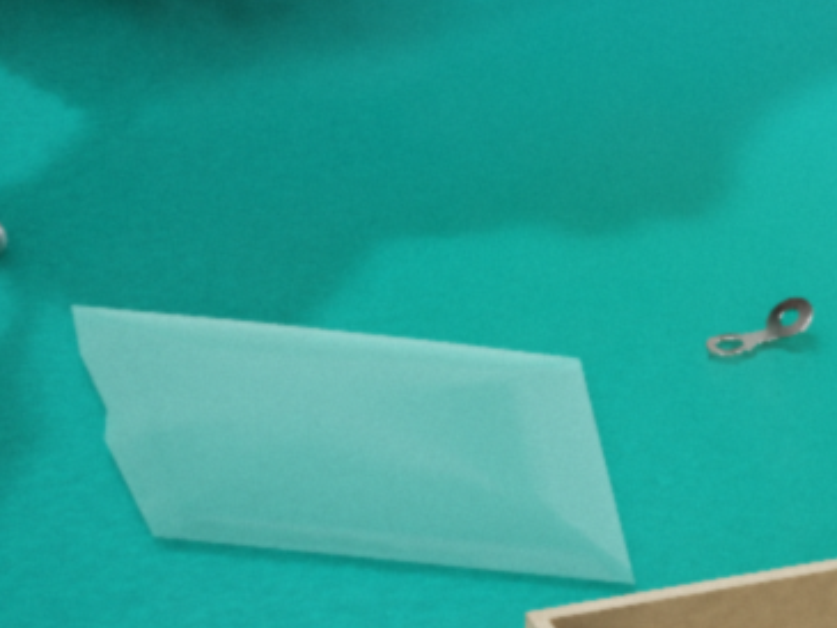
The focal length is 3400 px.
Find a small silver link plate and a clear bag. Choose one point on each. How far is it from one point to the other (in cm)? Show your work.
Small silver link plate: at (755, 340), depth ≈ 64.9 cm
Clear bag: at (317, 448), depth ≈ 59.3 cm
Gap across the image ≈ 7.9 cm
Depth gap = 64.9 - 59.3 = 5.6 cm
Distance = sqrt(gap across the image^2 + depth gap^2) = sqrt(7.9^2 + 5.6^2) = 9.7 cm
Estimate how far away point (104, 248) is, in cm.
66.3
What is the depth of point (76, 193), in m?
0.68
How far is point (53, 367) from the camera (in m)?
0.62
